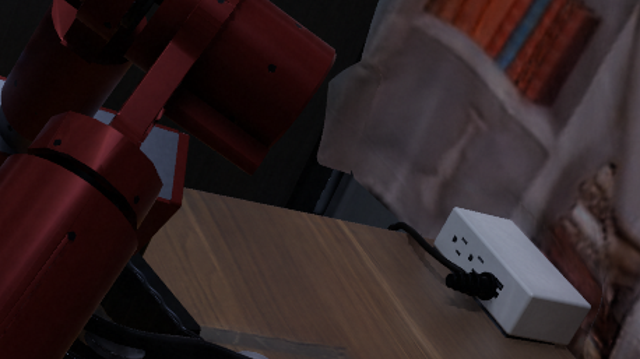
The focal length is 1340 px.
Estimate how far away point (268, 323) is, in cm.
100.2
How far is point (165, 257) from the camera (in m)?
1.029
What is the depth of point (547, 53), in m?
1.262
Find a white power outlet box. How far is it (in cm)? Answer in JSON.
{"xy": [516, 303], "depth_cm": 113.7}
